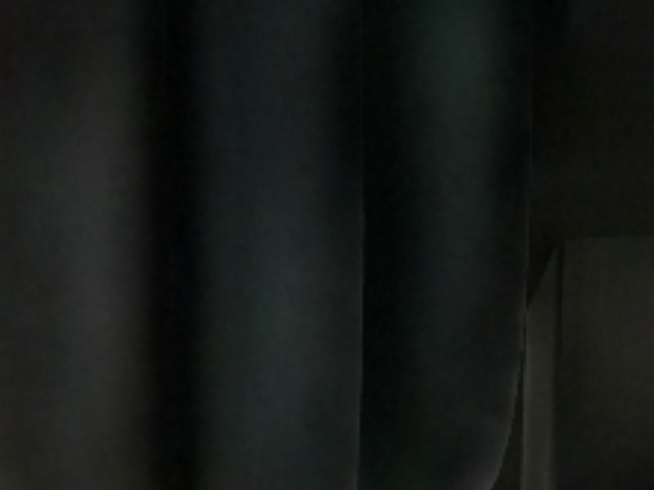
the camera and the spot at pixel column 162, row 46 more than 600 millimeters apart?
A) Yes B) No
B)
Distance of the spot at pixel column 480, row 488 from the lens?
A) 594 millimeters B) 348 millimeters
B)
What depth would a depth sensor at the camera report for the spot at pixel column 450, row 375?
A) 572 millimeters B) 1006 millimeters C) 325 millimeters
C)
Which is more close to camera, the spot at pixel column 566, row 188 or the spot at pixel column 474, row 274?
A) the spot at pixel column 474, row 274 B) the spot at pixel column 566, row 188
A)
Find the distance between the spot at pixel column 542, row 105 and the camera.
A) 77 millimeters B) 341 millimeters C) 162 millimeters
B)
How far from the camera would you say the spot at pixel column 411, row 357 is?
A) 488 millimeters B) 736 millimeters C) 324 millimeters
C)
Can you measure the spot at pixel column 566, row 188 to the spot at pixel column 162, row 46?
A) 88 millimeters B) 42 millimeters C) 61 millimeters
A)
